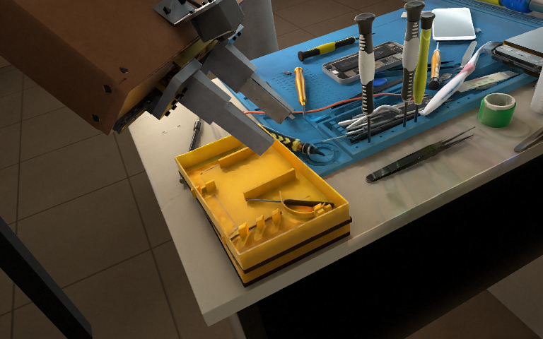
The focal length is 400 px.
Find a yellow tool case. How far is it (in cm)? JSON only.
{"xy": [262, 231], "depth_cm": 32.5}
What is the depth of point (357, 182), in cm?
39.2
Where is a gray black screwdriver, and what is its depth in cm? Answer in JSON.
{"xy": [410, 51], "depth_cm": 36.6}
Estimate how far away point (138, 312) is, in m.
1.189
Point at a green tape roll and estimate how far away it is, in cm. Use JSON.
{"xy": [497, 112], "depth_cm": 41.3}
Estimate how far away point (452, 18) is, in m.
0.632
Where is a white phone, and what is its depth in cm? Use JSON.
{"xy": [446, 30], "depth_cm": 60.2}
